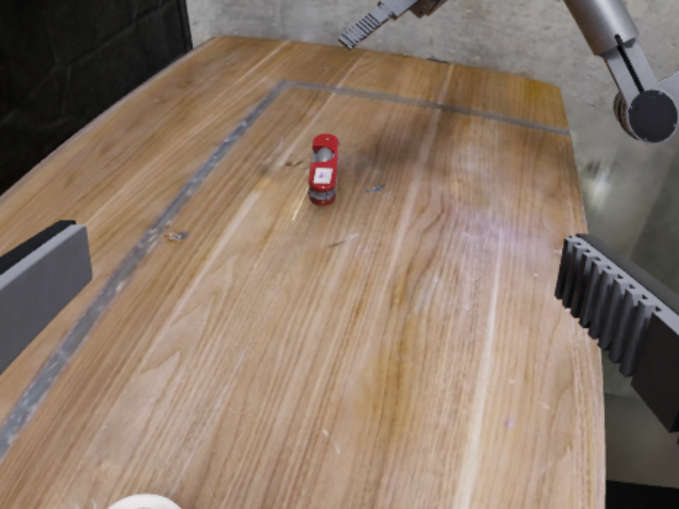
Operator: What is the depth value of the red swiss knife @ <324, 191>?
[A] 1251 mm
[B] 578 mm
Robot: B
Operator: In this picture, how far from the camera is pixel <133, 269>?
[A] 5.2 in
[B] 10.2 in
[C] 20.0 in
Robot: C
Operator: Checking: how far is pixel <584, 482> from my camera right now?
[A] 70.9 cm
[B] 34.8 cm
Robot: B
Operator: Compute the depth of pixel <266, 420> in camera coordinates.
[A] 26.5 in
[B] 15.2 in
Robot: B
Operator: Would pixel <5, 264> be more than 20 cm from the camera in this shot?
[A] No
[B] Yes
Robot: A
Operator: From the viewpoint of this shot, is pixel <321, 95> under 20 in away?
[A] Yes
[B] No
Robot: B
